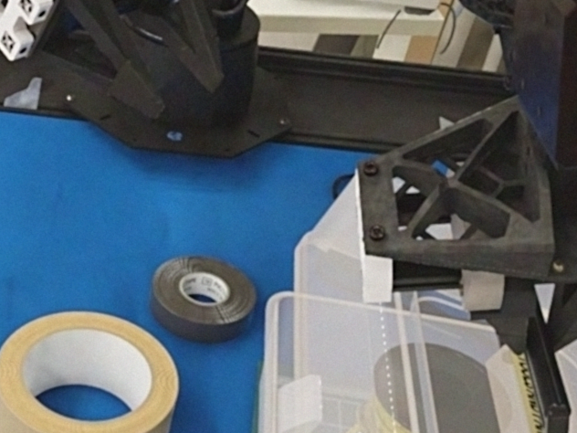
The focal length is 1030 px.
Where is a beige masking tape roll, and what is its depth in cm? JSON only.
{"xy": [33, 368], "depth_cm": 64.3}
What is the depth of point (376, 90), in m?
1.05
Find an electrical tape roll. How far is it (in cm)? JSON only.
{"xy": [194, 317], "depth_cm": 71.5}
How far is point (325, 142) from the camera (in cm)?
92.0
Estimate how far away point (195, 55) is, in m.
0.62
